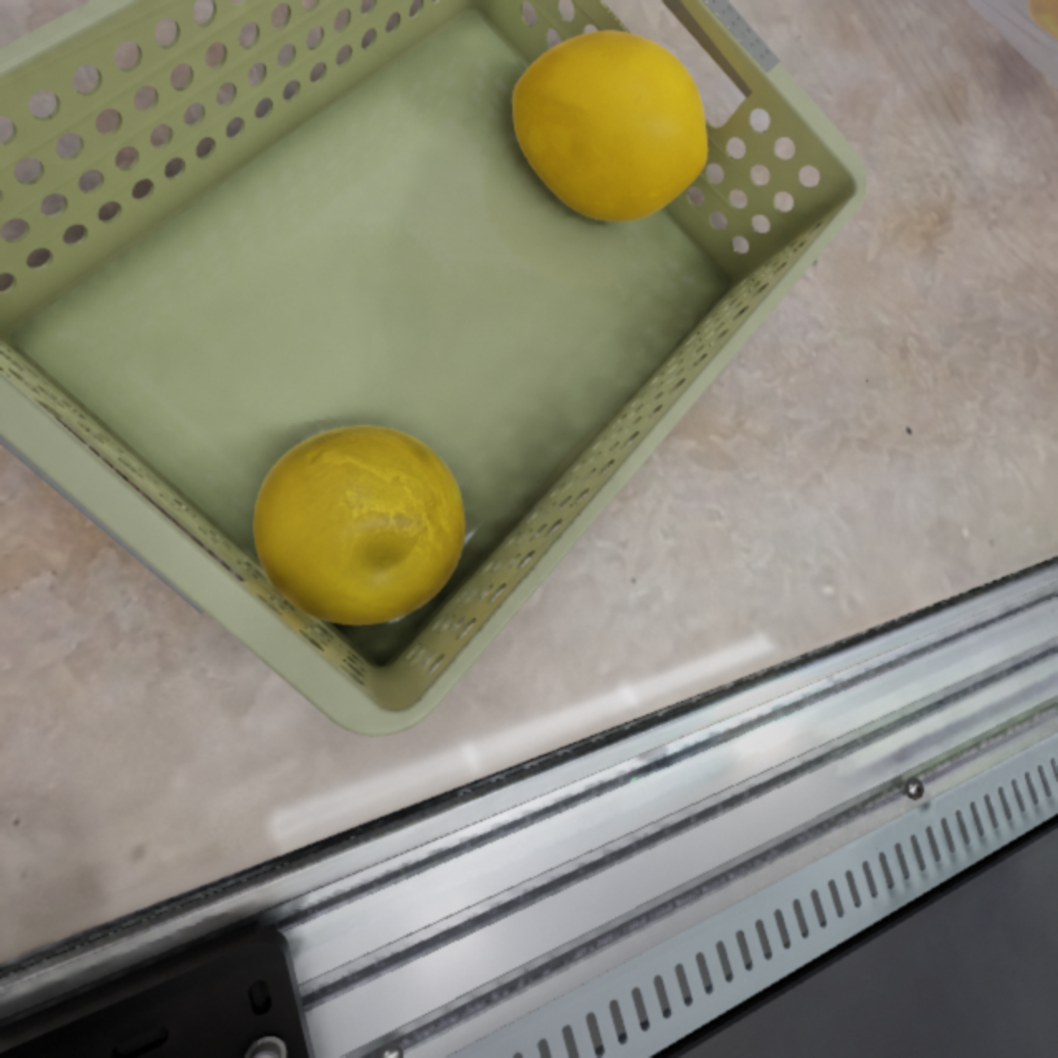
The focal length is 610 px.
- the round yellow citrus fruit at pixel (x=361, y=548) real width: 7.1 cm.
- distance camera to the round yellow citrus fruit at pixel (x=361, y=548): 20.0 cm.
